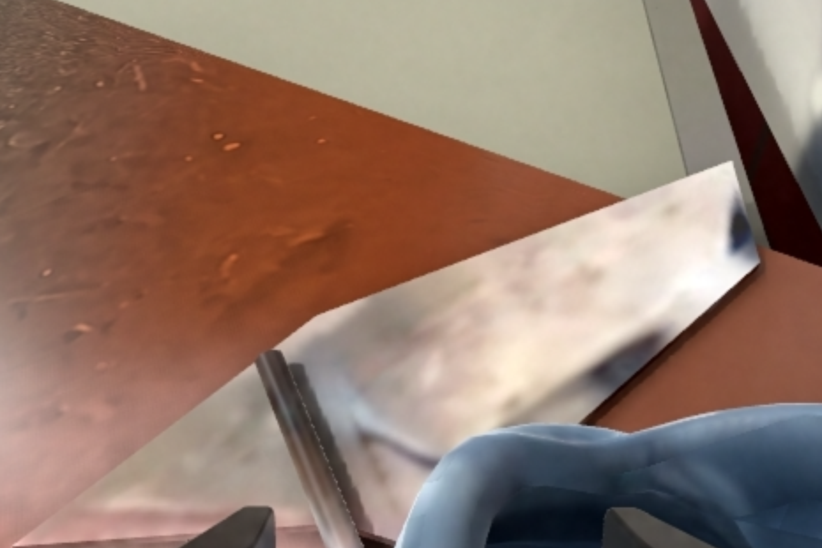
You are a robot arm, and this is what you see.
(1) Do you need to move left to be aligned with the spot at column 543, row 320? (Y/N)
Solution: N
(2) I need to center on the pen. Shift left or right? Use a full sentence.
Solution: Relative to the gripper, the pen is on the left.
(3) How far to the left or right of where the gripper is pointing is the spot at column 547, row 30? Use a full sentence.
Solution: The horizontal offset in the image from the tool tip to the spot at column 547, row 30 is 3.2 inches to the right.
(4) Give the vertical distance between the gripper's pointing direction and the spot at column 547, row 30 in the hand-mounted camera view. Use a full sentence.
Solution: In the end effector frame, the vertical misalignment between the approach axis and the spot at column 547, row 30 is 4.1 inches up.
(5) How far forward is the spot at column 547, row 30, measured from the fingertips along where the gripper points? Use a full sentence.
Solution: Depth-wise, along the approach, the spot at column 547, row 30 lies in front of the fingers by 14.2 inches.
